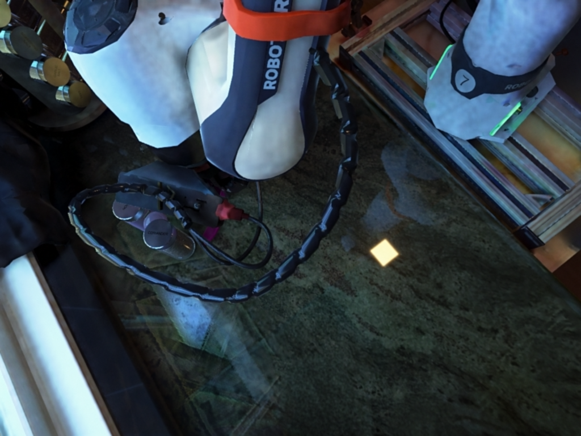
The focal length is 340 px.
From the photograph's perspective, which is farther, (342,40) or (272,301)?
(342,40)

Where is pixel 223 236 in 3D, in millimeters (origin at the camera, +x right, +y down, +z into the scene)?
(-112, 31, 572)

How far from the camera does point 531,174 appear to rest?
568 mm

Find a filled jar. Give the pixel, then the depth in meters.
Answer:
(182, 251), 0.531 meters

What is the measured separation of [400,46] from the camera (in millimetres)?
660

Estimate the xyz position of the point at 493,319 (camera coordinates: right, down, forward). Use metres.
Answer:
(0.295, 0.148, 0.498)

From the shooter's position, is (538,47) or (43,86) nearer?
(538,47)

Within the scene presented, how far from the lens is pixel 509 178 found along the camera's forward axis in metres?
0.608

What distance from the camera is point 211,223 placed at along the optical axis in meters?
0.391

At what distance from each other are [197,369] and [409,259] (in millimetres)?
364

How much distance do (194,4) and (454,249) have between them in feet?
1.553

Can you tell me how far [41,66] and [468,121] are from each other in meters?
0.674

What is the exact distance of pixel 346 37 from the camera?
0.731m

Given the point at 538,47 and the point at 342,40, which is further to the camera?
the point at 342,40

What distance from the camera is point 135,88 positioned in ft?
0.923

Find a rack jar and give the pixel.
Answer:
[75,99]

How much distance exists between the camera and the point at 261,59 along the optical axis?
0.675 ft

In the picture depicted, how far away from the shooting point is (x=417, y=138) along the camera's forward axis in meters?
0.647

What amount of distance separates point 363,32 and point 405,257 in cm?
45.2
